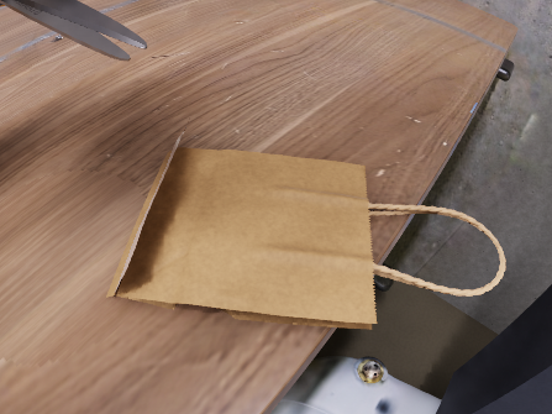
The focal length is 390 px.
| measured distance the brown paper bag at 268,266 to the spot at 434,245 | 994 millimeters |
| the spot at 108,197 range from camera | 227 millimeters |
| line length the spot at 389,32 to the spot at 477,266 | 794 millimeters |
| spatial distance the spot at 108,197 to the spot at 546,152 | 846 millimeters |
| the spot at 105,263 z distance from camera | 194 millimeters |
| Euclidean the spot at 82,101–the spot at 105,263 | 177 millimeters |
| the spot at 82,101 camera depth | 300 millimeters |
